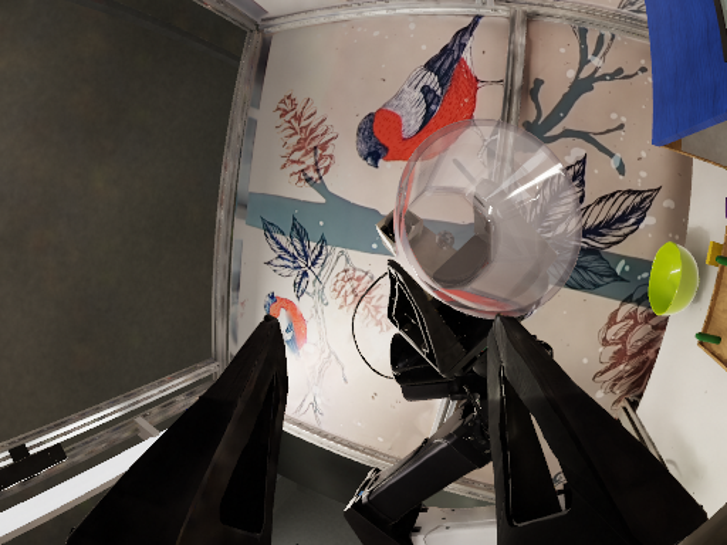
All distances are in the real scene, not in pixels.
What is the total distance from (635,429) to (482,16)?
841 mm

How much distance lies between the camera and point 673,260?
409 mm

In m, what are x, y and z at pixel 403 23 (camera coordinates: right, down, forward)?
(0.086, -0.528, 0.605)

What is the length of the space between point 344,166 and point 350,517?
0.636 meters

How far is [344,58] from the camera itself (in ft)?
2.203

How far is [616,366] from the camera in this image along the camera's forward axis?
1.752ft

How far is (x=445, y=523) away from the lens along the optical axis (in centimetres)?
35.5

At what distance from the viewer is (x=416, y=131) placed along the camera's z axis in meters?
0.642

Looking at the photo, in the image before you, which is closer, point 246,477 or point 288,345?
point 246,477

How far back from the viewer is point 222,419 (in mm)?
61

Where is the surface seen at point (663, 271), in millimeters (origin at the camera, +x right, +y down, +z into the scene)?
(500, -1, 429)

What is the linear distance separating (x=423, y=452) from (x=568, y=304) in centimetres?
40.9

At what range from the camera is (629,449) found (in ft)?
0.158

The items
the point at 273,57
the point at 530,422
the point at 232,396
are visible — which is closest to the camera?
the point at 232,396

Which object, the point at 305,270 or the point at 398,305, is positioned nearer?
the point at 398,305

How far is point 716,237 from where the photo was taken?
313 mm

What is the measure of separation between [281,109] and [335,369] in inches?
24.65
